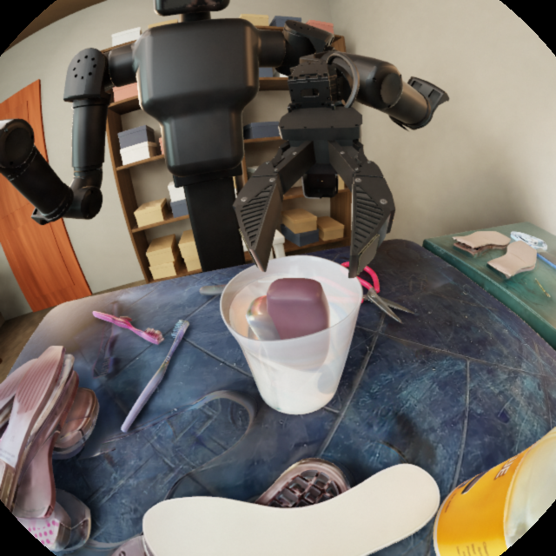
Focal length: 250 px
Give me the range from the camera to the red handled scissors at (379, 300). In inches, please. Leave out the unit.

13.2

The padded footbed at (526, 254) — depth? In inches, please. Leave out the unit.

15.5

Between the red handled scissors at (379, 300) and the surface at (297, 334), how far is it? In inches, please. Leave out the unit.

8.9

